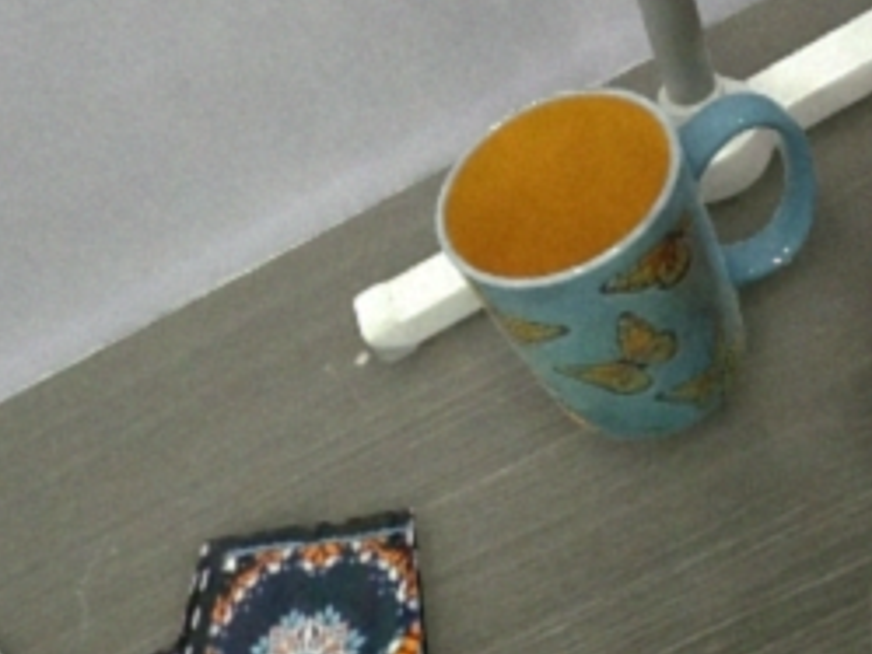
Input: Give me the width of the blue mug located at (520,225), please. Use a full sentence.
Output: Side to side, the width of the blue mug located at (520,225) is about 122 millimetres.
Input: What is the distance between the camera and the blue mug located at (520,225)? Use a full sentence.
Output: The distance between the lens and the blue mug located at (520,225) is 348 millimetres.
